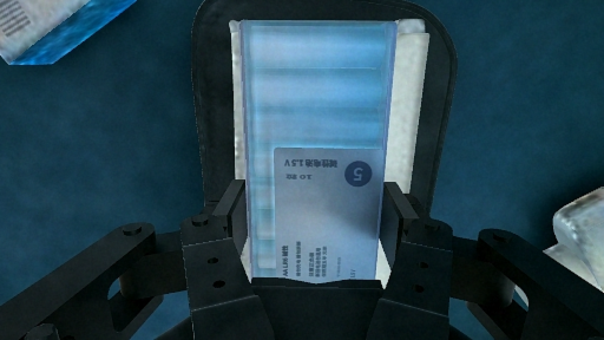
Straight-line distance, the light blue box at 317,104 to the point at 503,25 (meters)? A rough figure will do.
0.13 metres
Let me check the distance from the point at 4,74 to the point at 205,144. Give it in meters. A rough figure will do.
0.14 metres
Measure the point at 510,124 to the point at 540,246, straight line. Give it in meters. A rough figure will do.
0.09 metres
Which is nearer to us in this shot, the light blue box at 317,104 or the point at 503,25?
the light blue box at 317,104
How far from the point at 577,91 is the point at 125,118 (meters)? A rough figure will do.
0.26 metres
